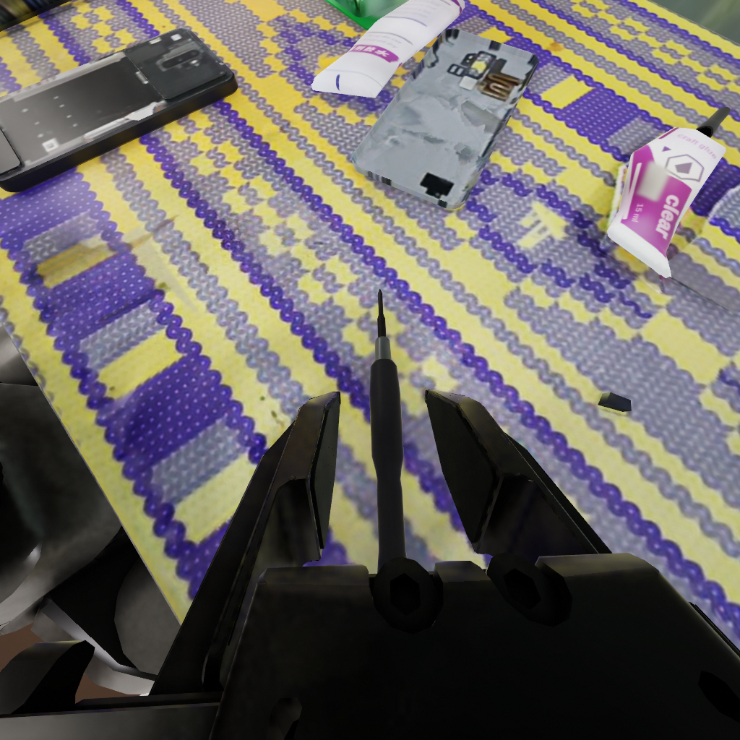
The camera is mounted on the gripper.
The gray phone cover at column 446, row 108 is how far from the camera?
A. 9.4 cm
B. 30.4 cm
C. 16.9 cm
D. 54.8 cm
C. 16.9 cm
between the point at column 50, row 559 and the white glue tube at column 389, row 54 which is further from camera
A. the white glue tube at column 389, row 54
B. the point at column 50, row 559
A. the white glue tube at column 389, row 54
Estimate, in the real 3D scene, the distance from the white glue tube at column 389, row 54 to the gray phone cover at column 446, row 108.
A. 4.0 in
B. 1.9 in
B. 1.9 in
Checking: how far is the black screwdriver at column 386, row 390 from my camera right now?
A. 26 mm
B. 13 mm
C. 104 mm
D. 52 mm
C. 104 mm
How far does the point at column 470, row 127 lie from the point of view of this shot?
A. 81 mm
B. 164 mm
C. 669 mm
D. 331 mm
B. 164 mm
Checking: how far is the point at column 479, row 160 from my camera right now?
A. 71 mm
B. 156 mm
B. 156 mm
